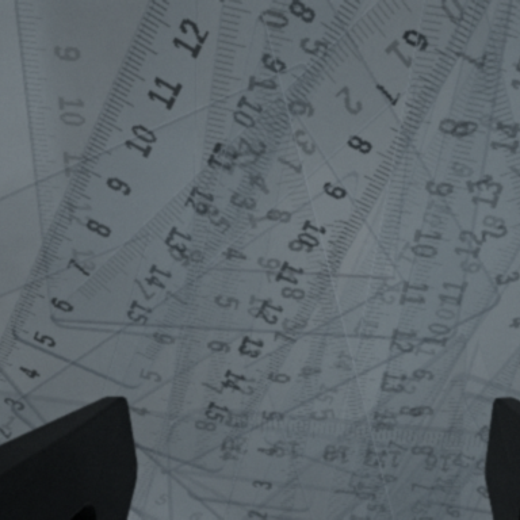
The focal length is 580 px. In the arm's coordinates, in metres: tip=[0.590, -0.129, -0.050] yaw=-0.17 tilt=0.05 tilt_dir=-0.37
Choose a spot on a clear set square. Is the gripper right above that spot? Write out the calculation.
Clear set square: pixel (268, 287)
Going straight down, the gripper lands at: (308, 360)
Gap right in the image ≈ -0.007 m
Gap up in the image ≈ 0.015 m
Image right, in the arm's axes = (cos(yaw), sin(yaw)) = (cos(-0.17), sin(-0.17)) = (0.986, -0.169)
Image up, in the arm's axes = (-sin(yaw), cos(yaw)) = (0.169, 0.986)
Move = gap right × image right + gap up × image up = -0.007 × (0.986, -0.169) + 0.015 × (0.169, 0.986) = (-0.004, 0.016) m
Target = tip + move = (0.590, -0.129) + (-0.004, 0.016) = (0.586, -0.113) m
Distance to move = √((-0.004)² + 0.016²) = 0.016 m
Lined up (within 0.02 m)? 0.016 < 0.02, so yes
